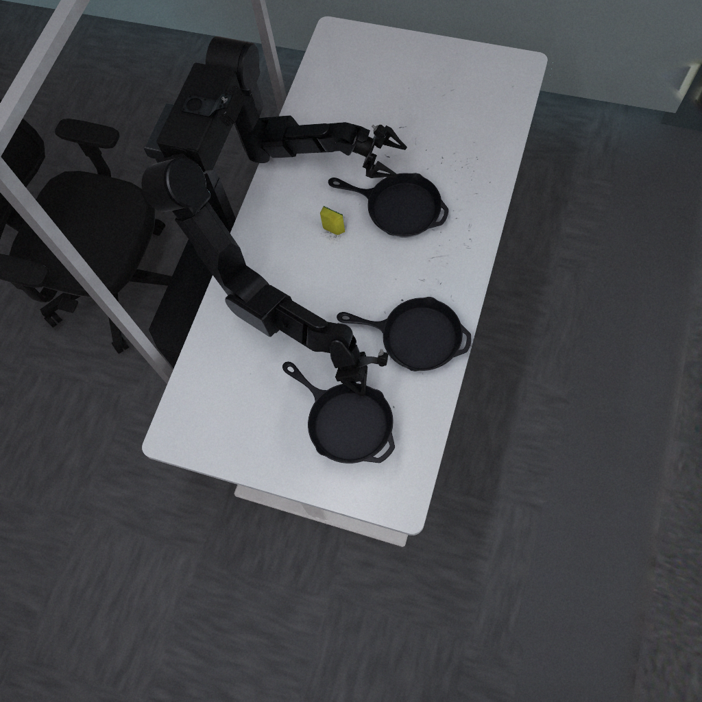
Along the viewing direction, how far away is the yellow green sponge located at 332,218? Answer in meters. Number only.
2.23

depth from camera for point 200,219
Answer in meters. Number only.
1.89

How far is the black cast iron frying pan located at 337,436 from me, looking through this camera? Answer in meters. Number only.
1.98

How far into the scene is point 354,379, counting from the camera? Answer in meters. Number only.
1.95

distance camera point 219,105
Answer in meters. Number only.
1.83

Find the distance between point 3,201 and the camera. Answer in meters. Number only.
2.75

